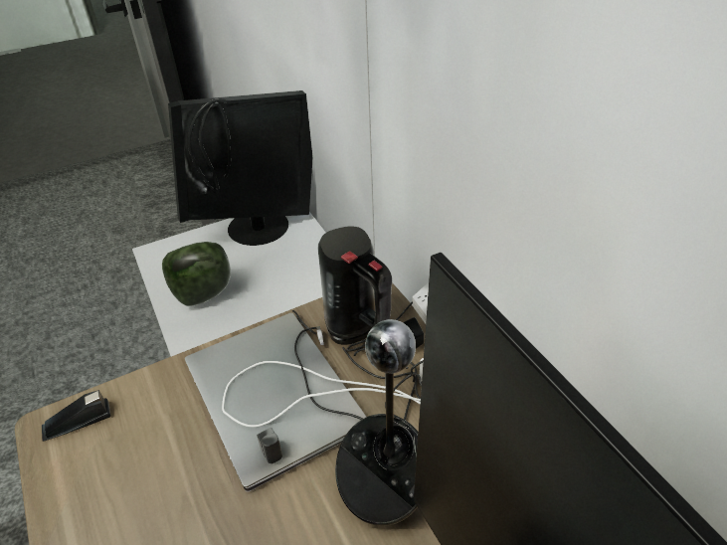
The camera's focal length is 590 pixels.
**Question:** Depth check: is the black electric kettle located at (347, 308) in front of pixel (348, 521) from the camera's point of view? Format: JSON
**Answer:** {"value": false}

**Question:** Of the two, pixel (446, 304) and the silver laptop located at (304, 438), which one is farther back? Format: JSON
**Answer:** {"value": "silver laptop located at (304, 438)"}

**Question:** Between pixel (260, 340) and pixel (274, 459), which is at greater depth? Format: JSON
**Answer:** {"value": "pixel (260, 340)"}

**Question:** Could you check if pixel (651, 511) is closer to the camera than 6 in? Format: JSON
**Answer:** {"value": false}

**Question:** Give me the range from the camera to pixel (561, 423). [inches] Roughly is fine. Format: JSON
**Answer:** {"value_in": 16}

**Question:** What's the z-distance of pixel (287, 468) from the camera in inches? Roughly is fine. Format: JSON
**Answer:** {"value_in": 37}

